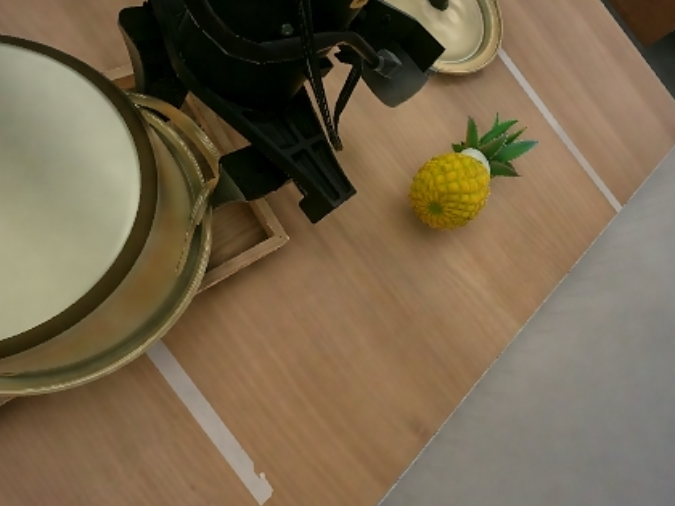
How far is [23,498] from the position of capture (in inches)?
8.60

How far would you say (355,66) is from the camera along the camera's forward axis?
0.15m

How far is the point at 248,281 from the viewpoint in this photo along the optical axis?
11.14 inches

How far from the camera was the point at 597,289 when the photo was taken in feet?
1.09

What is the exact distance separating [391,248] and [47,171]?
0.24 m

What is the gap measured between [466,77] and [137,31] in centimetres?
32.8

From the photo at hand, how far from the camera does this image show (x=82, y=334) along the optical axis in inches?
5.95

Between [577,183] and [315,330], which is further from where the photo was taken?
[577,183]

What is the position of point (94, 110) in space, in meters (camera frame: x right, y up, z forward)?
(-0.098, 0.057, 0.150)

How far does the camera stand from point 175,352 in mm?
258

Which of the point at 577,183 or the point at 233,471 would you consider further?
the point at 577,183

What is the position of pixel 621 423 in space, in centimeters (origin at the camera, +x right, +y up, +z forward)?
(14.3, -8.6, 20.9)

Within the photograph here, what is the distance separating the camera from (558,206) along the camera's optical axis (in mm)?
409

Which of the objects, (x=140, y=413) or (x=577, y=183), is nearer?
(x=140, y=413)

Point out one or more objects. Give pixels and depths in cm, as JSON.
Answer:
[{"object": "yellow pineapple", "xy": [436, 196], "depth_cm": 29.8}]

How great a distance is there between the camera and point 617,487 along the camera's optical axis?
0.598 feet

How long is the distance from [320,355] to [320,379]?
0.055ft

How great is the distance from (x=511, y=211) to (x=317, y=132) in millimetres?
265
